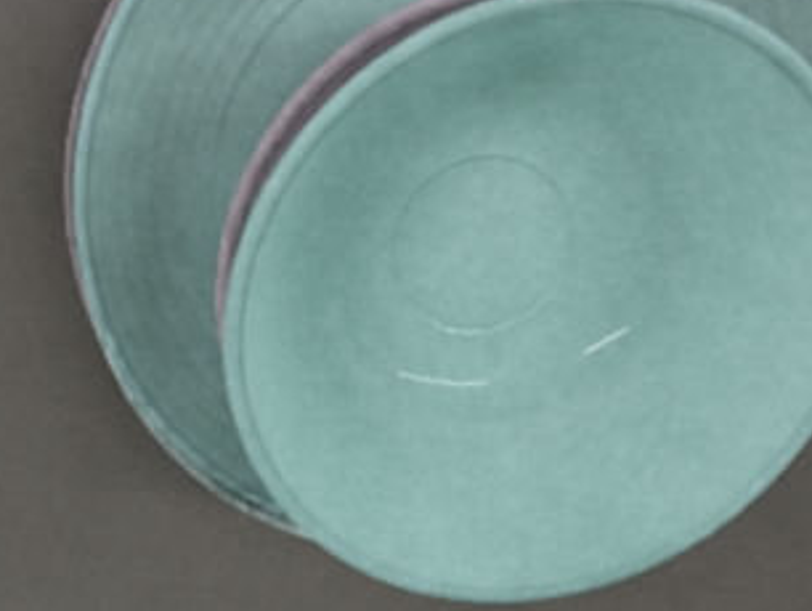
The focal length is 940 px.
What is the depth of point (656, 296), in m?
0.240
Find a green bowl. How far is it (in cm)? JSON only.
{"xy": [643, 344], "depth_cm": 24.3}
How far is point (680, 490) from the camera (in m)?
0.224
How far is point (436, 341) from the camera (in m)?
0.247
